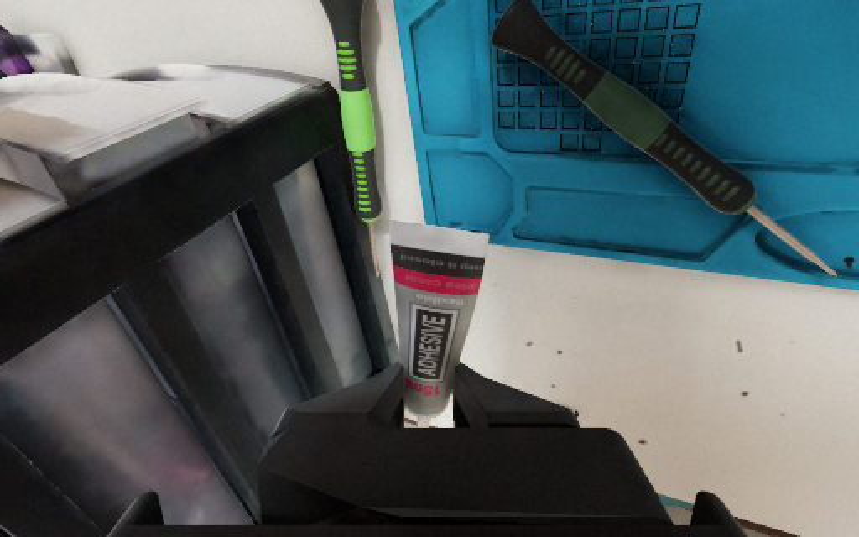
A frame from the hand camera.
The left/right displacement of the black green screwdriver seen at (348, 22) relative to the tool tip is 30 mm left.
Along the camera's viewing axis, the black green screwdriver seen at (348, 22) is 174 mm out.
